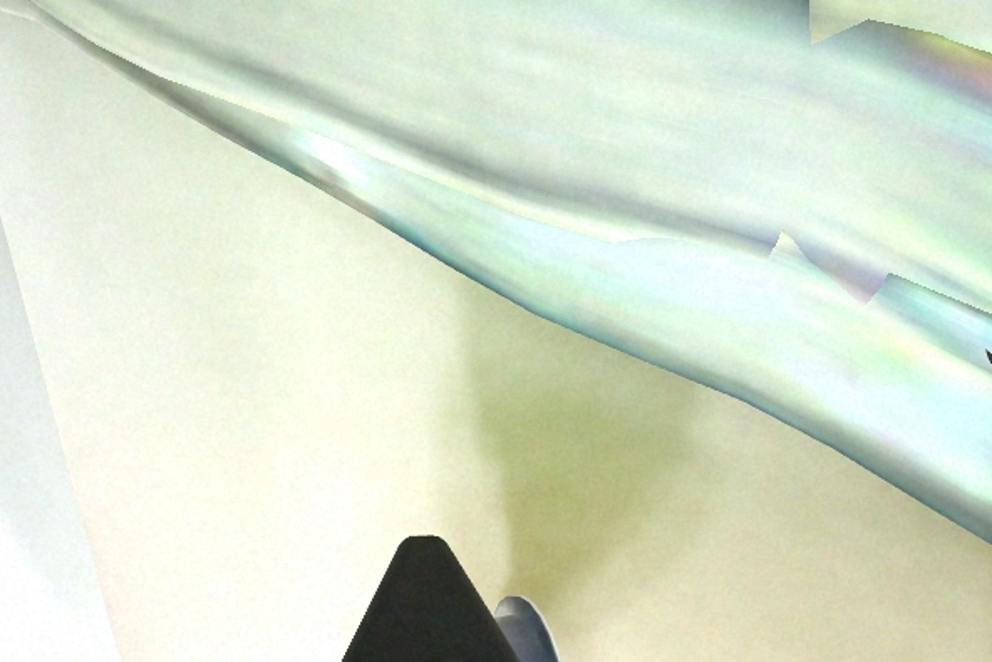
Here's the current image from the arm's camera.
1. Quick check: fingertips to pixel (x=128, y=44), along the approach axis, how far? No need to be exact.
1 inch.
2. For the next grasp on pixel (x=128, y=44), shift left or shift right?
Left.
